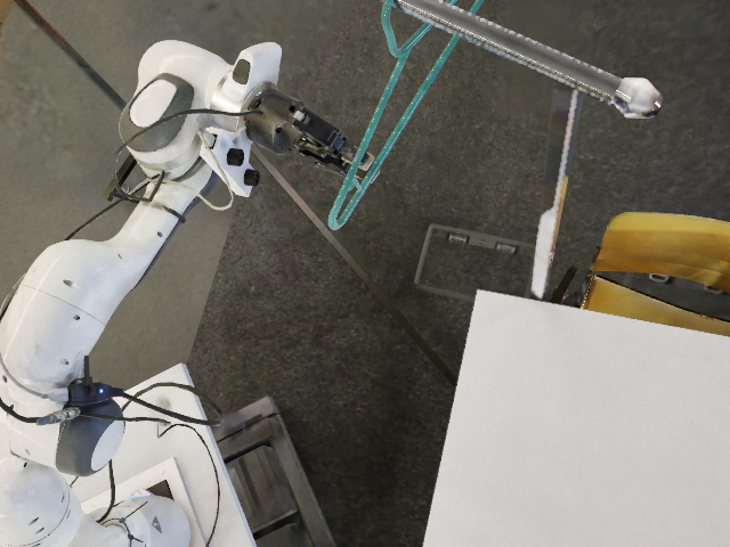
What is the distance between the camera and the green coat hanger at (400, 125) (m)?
0.97 m
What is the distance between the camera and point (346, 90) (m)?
2.57 m
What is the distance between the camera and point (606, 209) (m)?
2.31 m
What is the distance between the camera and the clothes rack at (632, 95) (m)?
0.69 m
